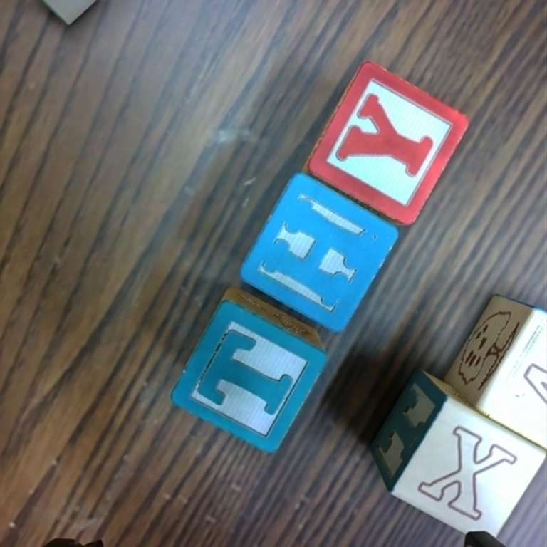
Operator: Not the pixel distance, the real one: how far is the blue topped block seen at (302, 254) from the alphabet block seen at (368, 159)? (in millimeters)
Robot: around 28mm
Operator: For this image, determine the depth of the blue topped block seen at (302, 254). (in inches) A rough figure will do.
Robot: around 6in
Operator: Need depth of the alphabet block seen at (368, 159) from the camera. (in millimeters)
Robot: around 143mm
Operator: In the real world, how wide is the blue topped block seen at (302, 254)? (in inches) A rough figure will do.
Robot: around 1in
